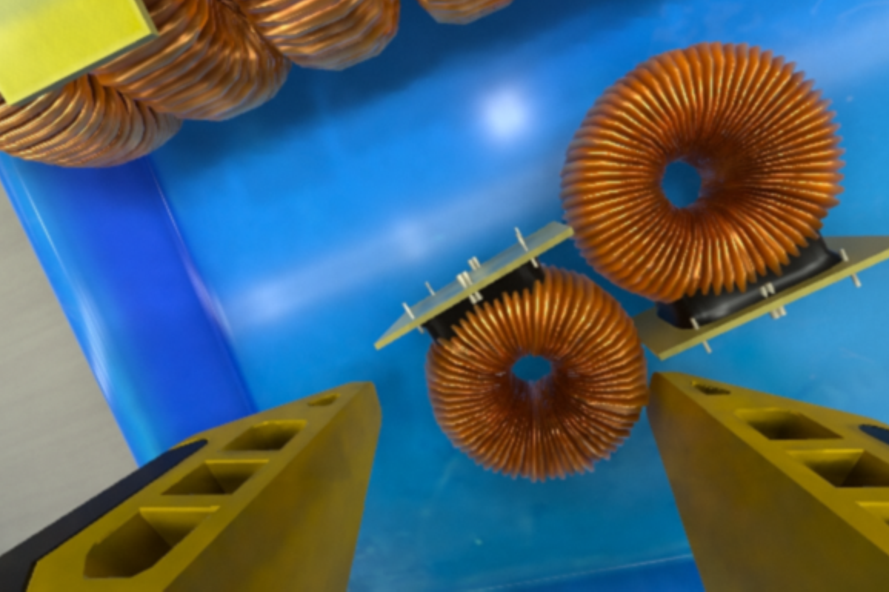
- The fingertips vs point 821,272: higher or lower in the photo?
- Lower.
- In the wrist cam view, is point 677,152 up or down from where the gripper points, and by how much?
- Up 5.7 cm.
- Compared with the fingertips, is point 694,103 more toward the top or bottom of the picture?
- Top.
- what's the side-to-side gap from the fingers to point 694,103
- Right 3.3 cm.
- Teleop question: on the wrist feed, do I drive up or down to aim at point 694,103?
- Up.
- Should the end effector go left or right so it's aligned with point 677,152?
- Right.
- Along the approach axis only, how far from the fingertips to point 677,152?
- 1.6 cm.
